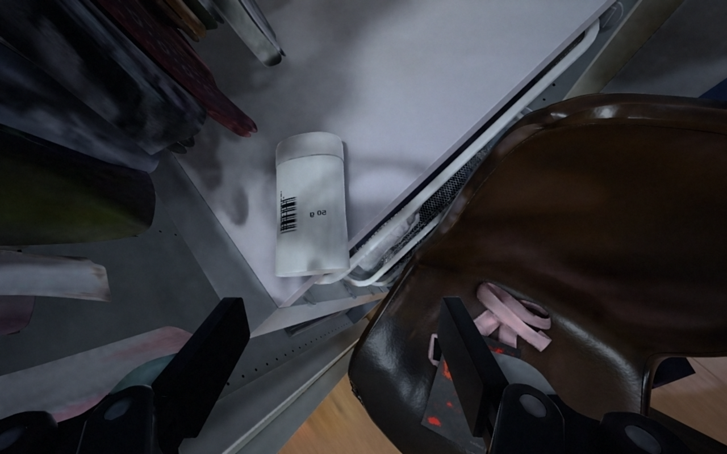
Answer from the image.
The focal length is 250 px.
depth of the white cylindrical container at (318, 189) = 0.190 m
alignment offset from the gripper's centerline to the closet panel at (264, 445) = Left 0.130 m, then down 0.339 m
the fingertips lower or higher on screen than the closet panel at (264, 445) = Higher
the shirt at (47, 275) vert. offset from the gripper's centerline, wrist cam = Up 0.009 m
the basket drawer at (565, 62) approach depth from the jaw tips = 0.224 m
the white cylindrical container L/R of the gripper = Left
